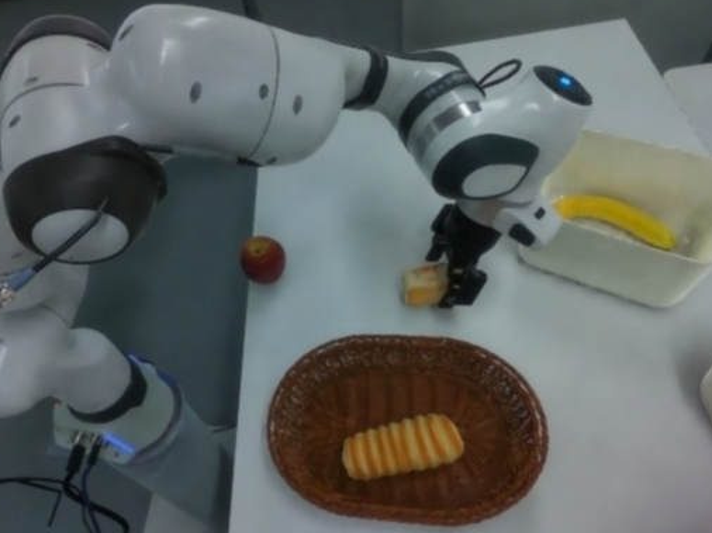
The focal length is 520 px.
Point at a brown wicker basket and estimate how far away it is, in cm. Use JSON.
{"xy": [387, 391], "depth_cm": 75.8}
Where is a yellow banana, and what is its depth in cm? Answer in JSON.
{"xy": [632, 221], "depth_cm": 81.1}
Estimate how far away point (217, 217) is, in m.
2.106
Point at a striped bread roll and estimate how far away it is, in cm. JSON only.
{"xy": [442, 446], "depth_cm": 65.9}
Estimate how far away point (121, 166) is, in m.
0.375
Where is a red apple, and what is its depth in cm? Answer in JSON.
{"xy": [269, 256], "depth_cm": 85.3}
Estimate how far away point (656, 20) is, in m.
1.622
